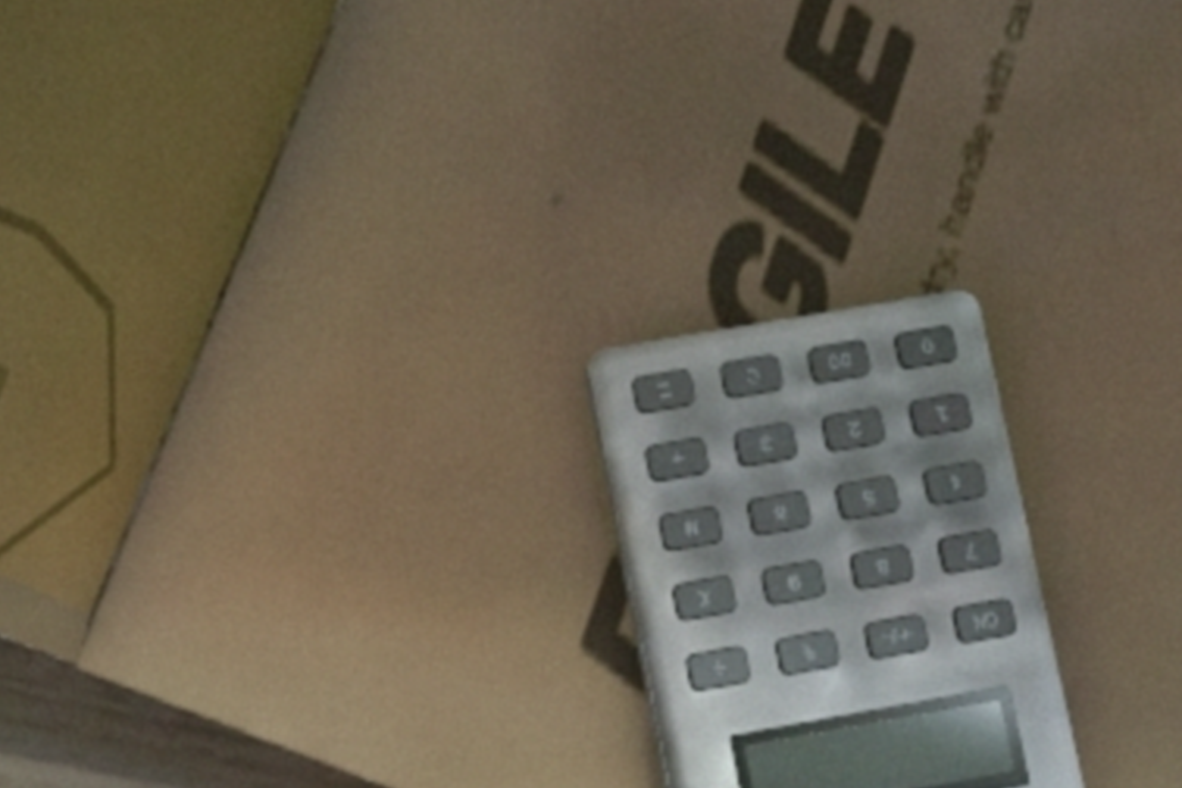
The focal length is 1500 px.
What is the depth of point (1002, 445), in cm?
20.2
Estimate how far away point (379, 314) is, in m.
0.207
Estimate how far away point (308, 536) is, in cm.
20.3
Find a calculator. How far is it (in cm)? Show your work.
Pixel: (883, 705)
Endpoints: (641, 675), (1040, 598)
Apparent size = √((1040 - 641)² + (675 - 598)²) = 406 px
Physical size ≈ 5.5 cm
Distance = focal length × physical size / apparent size = 1500 × 5.5 / 406 = 20.3 cm
